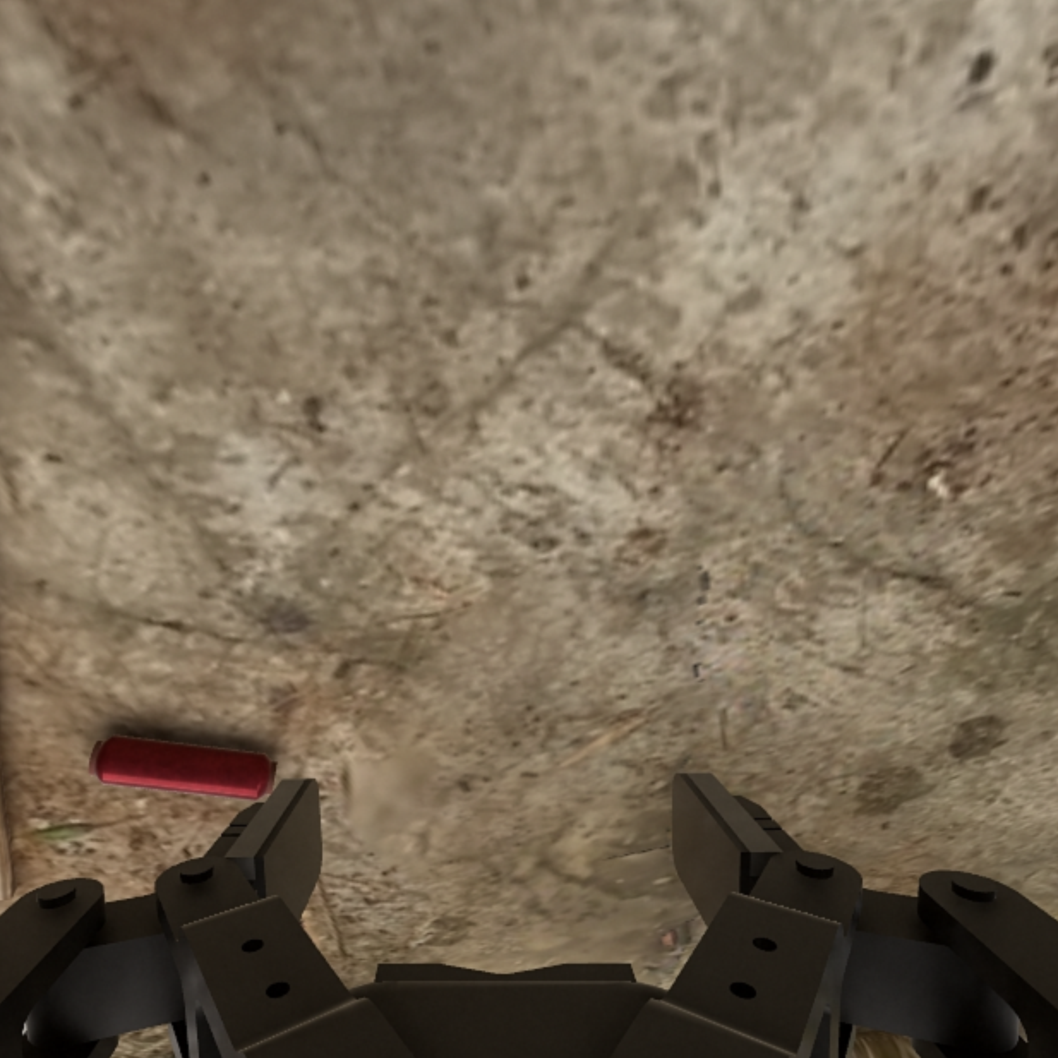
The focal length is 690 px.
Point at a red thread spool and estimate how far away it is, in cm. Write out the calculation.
Location: (122, 770)
Endpoints: (90, 757), (274, 777)
Apparent size = √((274 − 90)² + (777 − 757)²) = 185 px
True size ≈ 5.6 cm
Distance = focal length × true size ÷ apparent size = 690 × 5.6 ÷ 185 = 20.9 cm
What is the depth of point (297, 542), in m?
0.192
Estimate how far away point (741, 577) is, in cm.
21.1
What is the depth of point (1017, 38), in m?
0.141
